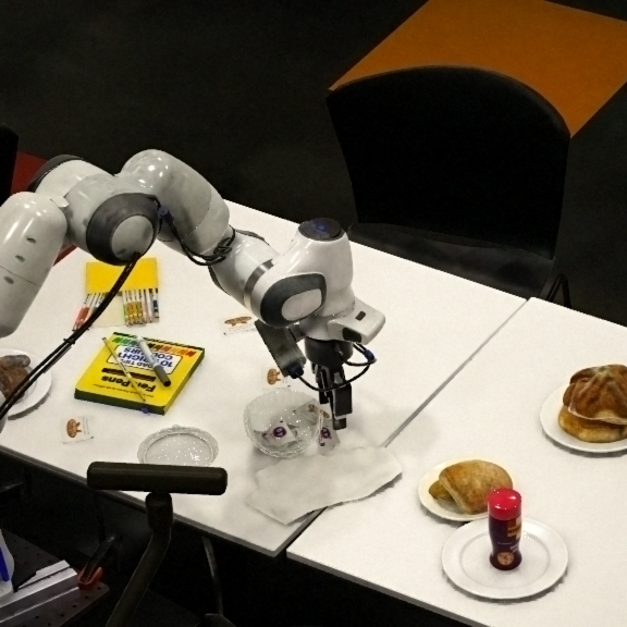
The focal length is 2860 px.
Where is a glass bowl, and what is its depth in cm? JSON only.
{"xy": [287, 401], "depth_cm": 451.9}
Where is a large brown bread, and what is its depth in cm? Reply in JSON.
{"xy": [603, 401], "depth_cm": 442.2}
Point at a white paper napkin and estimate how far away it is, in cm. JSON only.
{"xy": [349, 474], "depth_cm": 441.7}
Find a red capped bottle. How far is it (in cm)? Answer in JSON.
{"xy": [505, 536], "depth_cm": 417.7}
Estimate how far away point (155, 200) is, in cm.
400.4
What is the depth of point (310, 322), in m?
4.34
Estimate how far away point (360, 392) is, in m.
4.60
